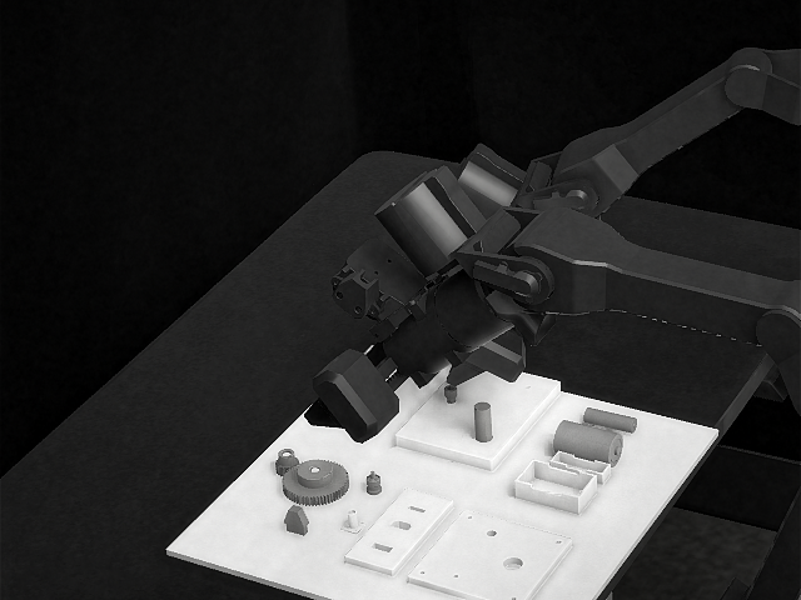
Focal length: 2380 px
**Question:** Edge to edge, how wide is the large grey gear seen at (314,488)? (in feet) Reply in plain English.
**Answer:** 0.2 ft, roughly.

**Question:** Would you mind estimating how wide the large grey cylinder seen at (606,443) is? (in feet) Reply in plain English.
**Answer:** I'd put it at 0.1 ft.

**Question:** In the actual world, the grey cylinder seen at (592,416) is how far from the large grey gear seen at (314,488)? (in feet) Reply in plain English.
**Answer:** Around 0.9 ft, point to point.

**Question:** What is the true length of the large grey cylinder seen at (606,443), not its size in pixels? (in feet) Reply in plain English.
**Answer:** Estimated 0.2 ft.

